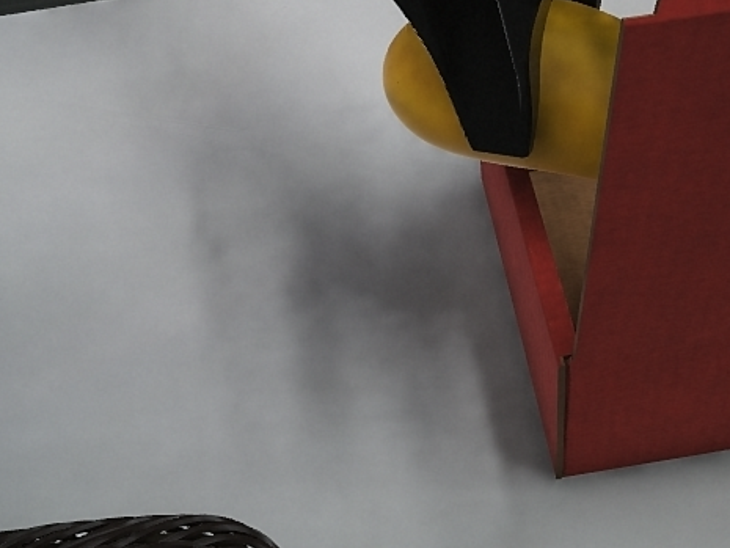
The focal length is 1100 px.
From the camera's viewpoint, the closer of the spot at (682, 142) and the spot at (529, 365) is the spot at (682, 142).
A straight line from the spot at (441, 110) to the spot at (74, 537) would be 17.1 centimeters long.
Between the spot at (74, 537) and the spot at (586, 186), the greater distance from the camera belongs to the spot at (586, 186).
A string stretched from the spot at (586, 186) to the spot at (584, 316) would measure 18.7 centimeters.
